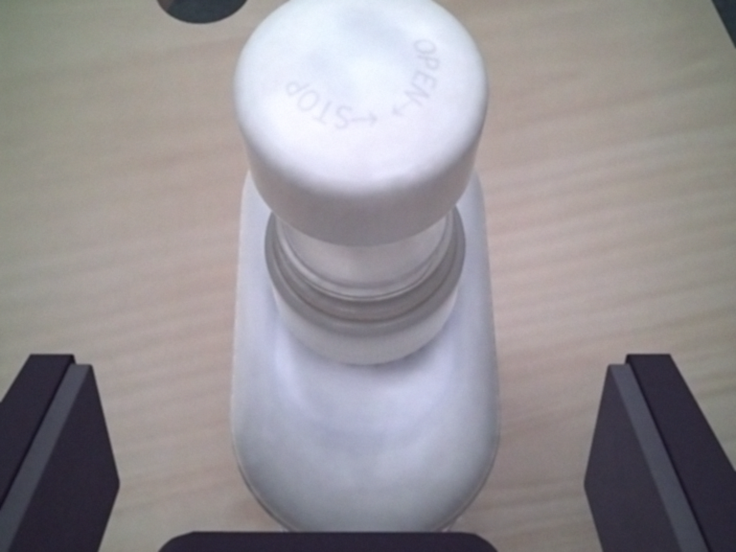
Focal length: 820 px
the spot at column 117, row 323 distance from viewpoint ... 35cm.
sensor-to-spot at column 678, row 209 distance ... 37cm.
estimated depth of the spot at column 356, row 417 ... 15cm.
the spot at column 637, row 548 depth from viewpoint ... 11cm.
the spot at column 448, row 35 camera depth ... 10cm.
Euclidean distance the spot at column 678, row 209 to the spot at column 646, row 90 ... 6cm.
